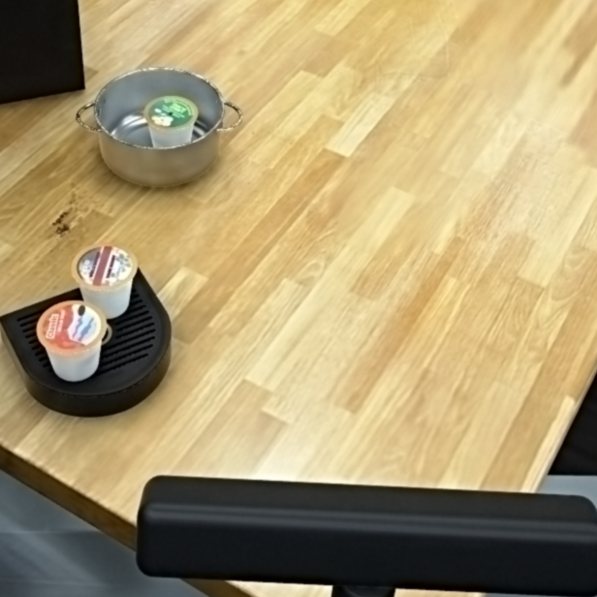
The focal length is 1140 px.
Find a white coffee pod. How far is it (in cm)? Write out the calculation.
Pixel: (56, 330)
Endpoints: (60, 303), (93, 373)
Size in the image = √((93 − 60)² + (373 − 303)²) = 77 px
Physical size ≈ 5.8 cm
Distance from the camera = focal length × physical size ÷ size in the image = 1140 × 5.8 ÷ 77 = 85.9 cm
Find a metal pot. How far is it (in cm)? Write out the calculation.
Pixel: (116, 122)
Endpoints: (114, 78), (206, 170)
Size in the image = √((206 − 114)² + (170 − 78)²) = 130 px
Physical size ≈ 12.8 cm
Distance from the camera = focal length × physical size ÷ size in the image = 1140 × 12.8 ÷ 130 = 112.2 cm
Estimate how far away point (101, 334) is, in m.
0.836
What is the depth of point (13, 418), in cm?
86.5
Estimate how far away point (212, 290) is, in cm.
97.2
